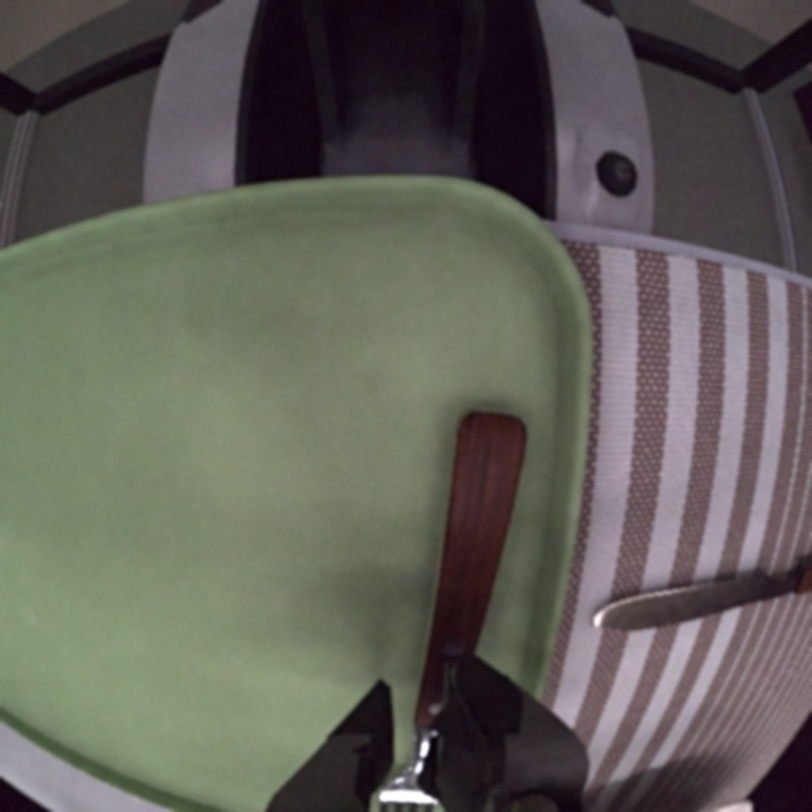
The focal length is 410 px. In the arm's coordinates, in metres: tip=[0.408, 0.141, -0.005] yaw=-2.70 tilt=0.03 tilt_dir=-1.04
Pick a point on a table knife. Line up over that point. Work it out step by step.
Table knife: pixel (666, 606)
Where the gripper would land: (409, 678)
Gap right in the image ≈ 0.084 m
Gap up in the image ≈ 0.017 m
Image right, in the arm's axes = (cos(yaw), sin(yaw)) = (cos(-2.70), sin(-2.70)) = (-0.904, -0.427)
Image up, in the arm's axes = (-sin(yaw), cos(yaw)) = (0.427, -0.904)
Move = gap right · image right + gap up · image up = 0.084 · (-0.904, -0.427) + 0.017 · (0.427, -0.904) = (-0.069, -0.051) m
New position = tip + move = (0.408, 0.141) + (-0.069, -0.051) = (0.339, 0.090) m
Distance to move = √((-0.069)² + (-0.051)²) = 0.086 m
Lined up already (within 0.02 m)? 0.086 ≥ 0.02, so no
